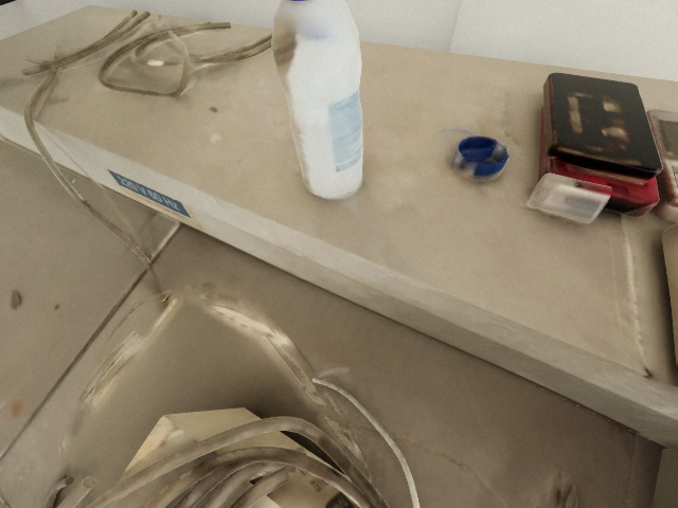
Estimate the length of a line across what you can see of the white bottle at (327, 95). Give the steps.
Actual span ≈ 4.4 cm
Edge pixels: (286, 100), (358, 93)
Span in pixels = √((358 - 286)² + (100 - 93)²) = 72 px
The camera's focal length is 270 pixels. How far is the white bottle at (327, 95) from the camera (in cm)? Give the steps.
Depth = focal length · actual span / span in pixels = 270 · 4.4 / 72 = 16.5 cm
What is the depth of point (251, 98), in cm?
31.5
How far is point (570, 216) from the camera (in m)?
0.179
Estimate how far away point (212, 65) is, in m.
0.374
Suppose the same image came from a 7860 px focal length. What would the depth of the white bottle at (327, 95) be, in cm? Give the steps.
Depth = focal length · actual span / span in pixels = 7860 · 4.4 / 72 = 480.3 cm
